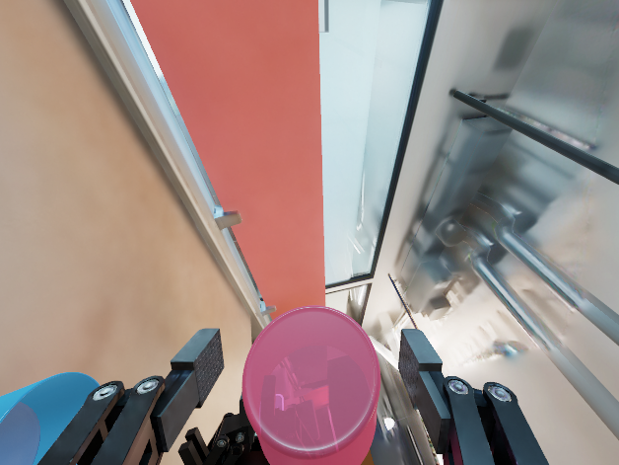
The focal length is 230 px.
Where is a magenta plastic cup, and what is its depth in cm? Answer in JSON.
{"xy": [319, 391], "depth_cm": 8.9}
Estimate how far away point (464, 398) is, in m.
0.060
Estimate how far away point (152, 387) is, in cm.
6.4
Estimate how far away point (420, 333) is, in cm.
8.7
